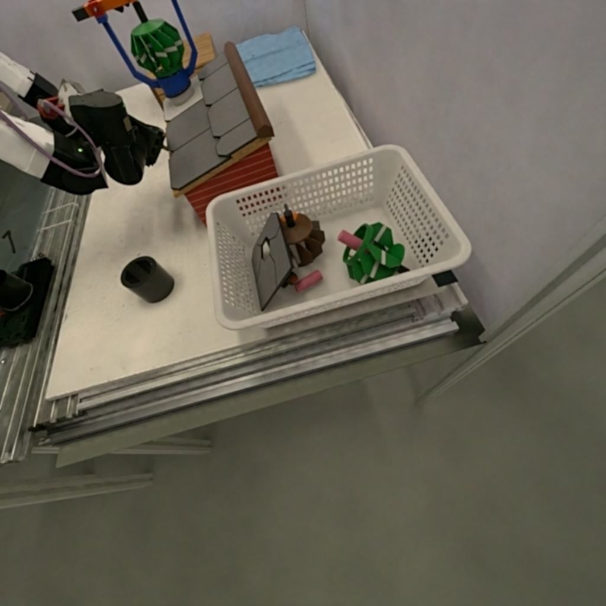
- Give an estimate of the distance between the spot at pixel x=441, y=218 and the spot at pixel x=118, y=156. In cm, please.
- ~50.3 centimeters
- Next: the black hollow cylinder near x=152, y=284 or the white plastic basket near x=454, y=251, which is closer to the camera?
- The white plastic basket
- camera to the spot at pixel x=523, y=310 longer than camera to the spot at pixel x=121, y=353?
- No
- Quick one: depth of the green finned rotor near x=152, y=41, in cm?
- ~54.2 centimeters
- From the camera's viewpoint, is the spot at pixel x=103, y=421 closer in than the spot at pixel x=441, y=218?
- No
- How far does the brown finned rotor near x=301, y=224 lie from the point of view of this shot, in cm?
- ~47.2 centimeters
